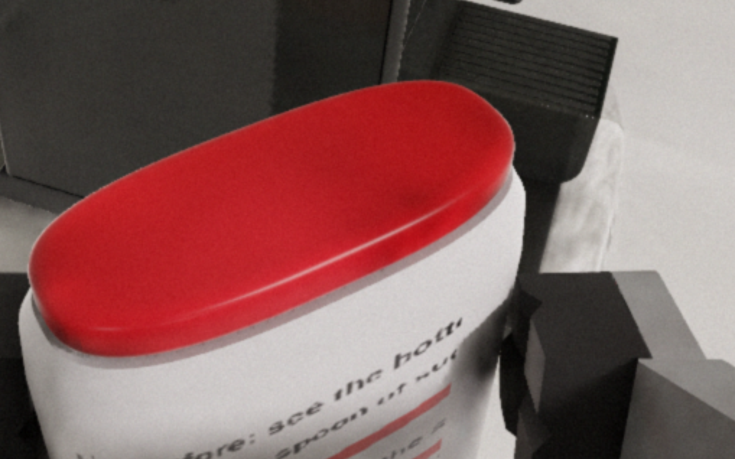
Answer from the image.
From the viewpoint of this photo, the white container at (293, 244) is eighty-nine millimetres away.
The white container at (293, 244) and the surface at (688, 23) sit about six hundred ninety-four millimetres from each other.
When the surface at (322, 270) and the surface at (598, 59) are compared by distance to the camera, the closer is the surface at (322, 270).
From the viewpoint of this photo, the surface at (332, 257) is eighty-nine millimetres away.
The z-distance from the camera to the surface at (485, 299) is one hundred four millimetres.
